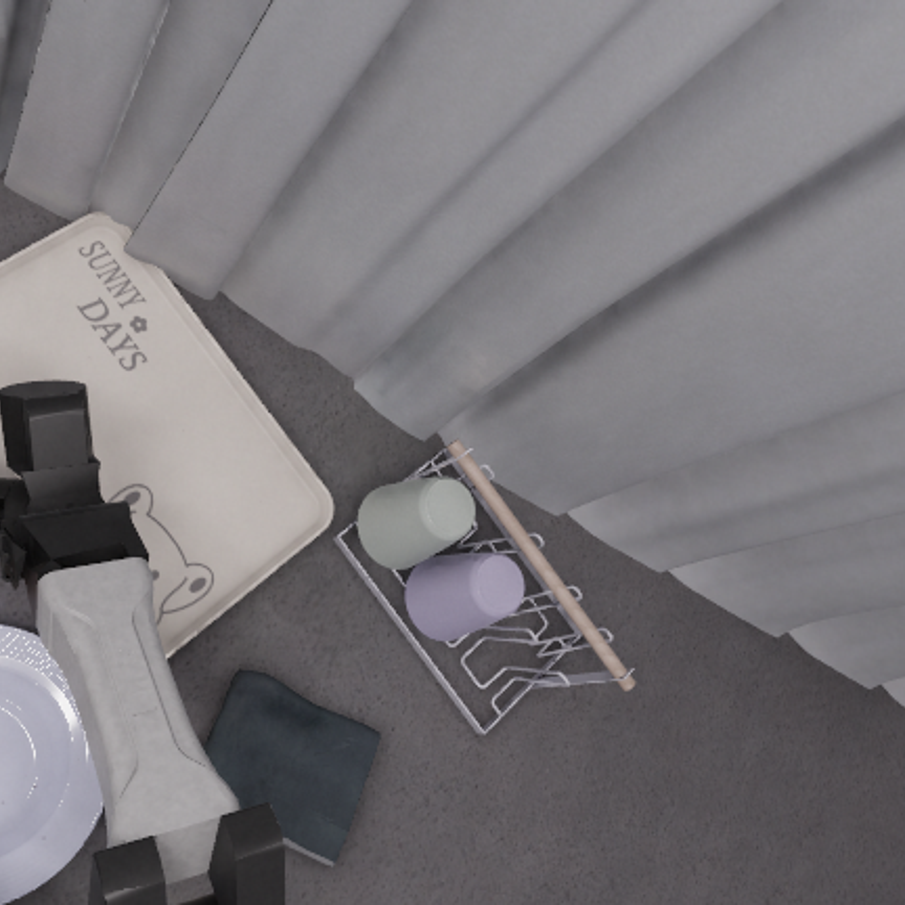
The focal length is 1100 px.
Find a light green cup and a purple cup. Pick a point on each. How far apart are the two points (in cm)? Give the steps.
Light green cup: pixel (424, 520), depth ≈ 98.7 cm
Purple cup: pixel (493, 587), depth ≈ 100.1 cm
Gap across the image ≈ 8.9 cm
Depth gap = 100.1 - 98.7 = 1.4 cm
Distance = √(gap across the image² + depth gap²) = √(8.9² + 1.4²) = 9.0 cm
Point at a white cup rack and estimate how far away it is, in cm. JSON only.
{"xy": [497, 510], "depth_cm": 100.0}
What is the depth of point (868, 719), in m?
1.342
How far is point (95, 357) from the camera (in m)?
1.040
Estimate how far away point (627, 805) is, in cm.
117.2
